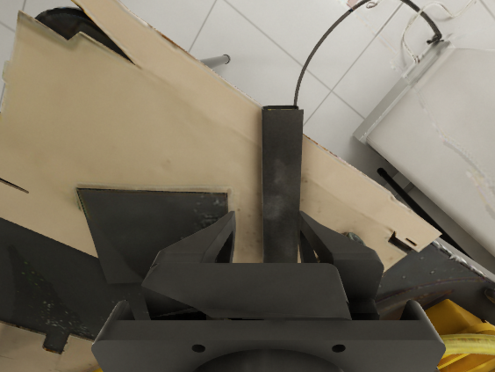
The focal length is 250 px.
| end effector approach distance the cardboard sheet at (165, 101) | 27 mm. |
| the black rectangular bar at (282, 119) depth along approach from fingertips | 11 mm. |
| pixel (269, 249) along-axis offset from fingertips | 11 mm. |
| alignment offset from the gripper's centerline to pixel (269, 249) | Right: 3 mm, down: 39 mm. |
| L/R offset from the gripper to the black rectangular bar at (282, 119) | Right: 9 mm. |
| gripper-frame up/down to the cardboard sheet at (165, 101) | Up: 74 mm. |
